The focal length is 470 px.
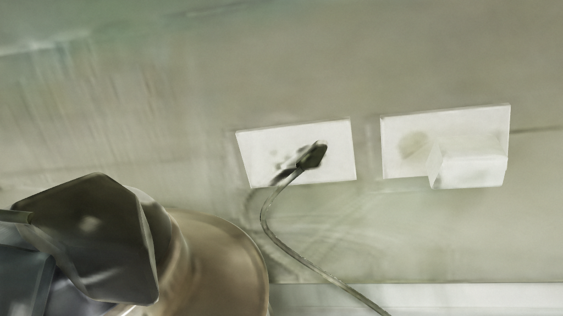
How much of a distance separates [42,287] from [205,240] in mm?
175

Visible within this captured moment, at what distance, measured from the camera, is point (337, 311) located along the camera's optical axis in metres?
0.57

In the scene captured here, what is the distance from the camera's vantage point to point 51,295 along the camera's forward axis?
317mm

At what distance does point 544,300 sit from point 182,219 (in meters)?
0.41

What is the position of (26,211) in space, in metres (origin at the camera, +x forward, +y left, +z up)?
(0.327, 0.179, -0.038)

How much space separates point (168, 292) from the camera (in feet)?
1.19

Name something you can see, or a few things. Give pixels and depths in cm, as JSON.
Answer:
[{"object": "white box", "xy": [462, 158], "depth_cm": 41.7}]

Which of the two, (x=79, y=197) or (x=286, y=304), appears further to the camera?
(x=286, y=304)

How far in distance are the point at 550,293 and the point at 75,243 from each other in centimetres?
48.8

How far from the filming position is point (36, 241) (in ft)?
1.08

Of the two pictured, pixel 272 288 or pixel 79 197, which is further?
pixel 272 288

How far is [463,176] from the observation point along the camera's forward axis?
424 mm

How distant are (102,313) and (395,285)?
350mm

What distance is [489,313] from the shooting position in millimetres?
526

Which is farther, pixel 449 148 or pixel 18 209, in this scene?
pixel 449 148

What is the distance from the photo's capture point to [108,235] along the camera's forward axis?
307mm

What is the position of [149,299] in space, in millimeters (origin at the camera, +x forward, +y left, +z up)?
(313, 89, -95)

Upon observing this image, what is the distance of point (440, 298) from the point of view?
540 millimetres
